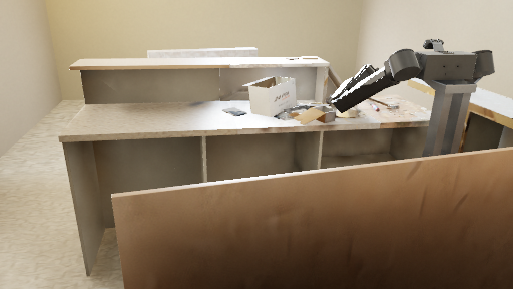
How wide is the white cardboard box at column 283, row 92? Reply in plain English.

Around 0.30 m, I'd say.

